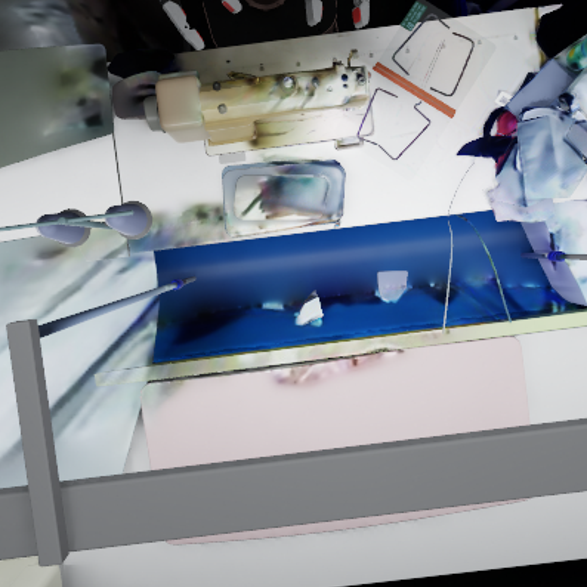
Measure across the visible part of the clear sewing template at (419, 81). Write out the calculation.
Actual size ≈ 44.6 cm
Edge pixels: (371, 158), (458, 20)
Size in pixels = √((458 − 371)² + (158 − 20)²) = 163 px
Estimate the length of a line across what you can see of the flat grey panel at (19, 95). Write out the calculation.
Actual size ≈ 30.4 cm
Edge pixels: (14, 50), (28, 159)
Size in pixels = √((28 − 14)² + (159 − 50)²) = 110 px
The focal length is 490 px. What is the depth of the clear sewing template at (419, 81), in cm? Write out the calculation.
Distance from the camera = focal length × actual size / size in pixels = 490 × 44.6 / 163 = 134.1 cm
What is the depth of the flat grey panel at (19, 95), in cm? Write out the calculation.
Distance from the camera = focal length × actual size / size in pixels = 490 × 30.4 / 110 = 135.4 cm
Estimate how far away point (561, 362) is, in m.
1.412
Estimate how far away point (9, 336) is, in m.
0.564
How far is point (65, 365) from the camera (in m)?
1.379
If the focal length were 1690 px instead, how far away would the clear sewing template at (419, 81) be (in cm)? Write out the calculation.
Distance from the camera = focal length × actual size / size in pixels = 1690 × 44.6 / 163 = 462.4 cm
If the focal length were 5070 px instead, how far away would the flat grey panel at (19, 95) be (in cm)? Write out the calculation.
Distance from the camera = focal length × actual size / size in pixels = 5070 × 30.4 / 110 = 1401.2 cm
